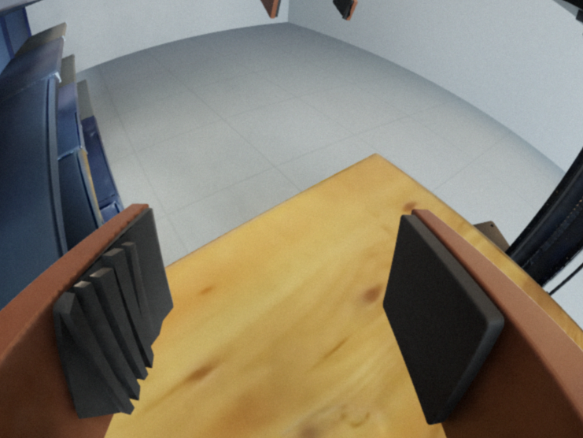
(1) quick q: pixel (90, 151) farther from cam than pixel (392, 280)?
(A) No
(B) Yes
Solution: B
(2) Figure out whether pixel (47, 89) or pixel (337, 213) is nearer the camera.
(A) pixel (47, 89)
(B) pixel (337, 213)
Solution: B
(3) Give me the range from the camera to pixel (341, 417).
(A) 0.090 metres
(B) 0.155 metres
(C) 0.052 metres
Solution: B
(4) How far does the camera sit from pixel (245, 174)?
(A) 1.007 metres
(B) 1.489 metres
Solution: B
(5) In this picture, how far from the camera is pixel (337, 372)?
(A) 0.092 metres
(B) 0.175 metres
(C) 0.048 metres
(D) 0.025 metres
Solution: B
